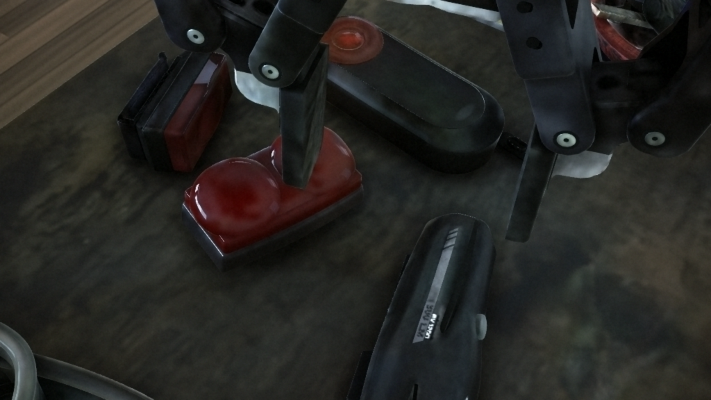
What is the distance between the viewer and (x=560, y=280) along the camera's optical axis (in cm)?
33.6

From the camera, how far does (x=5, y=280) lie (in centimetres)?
32.1

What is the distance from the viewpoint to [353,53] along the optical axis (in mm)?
375

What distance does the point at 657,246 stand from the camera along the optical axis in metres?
0.349

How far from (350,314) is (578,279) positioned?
90 millimetres

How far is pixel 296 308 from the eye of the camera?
32.1 cm

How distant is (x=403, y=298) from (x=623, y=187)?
12.6 cm

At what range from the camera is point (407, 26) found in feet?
1.397

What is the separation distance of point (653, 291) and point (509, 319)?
0.059 m

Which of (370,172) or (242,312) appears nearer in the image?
(242,312)

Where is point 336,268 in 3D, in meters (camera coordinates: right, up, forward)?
(-0.007, -0.026, 0.333)

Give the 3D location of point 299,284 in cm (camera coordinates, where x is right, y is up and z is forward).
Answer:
(-2.1, -3.2, 32.7)

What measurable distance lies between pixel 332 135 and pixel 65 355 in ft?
0.404

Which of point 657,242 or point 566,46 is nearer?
point 566,46

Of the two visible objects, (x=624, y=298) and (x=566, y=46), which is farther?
(x=624, y=298)

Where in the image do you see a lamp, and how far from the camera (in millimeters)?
[167, 101], 348 millimeters

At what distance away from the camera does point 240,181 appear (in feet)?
1.007

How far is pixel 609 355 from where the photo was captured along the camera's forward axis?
0.316 metres
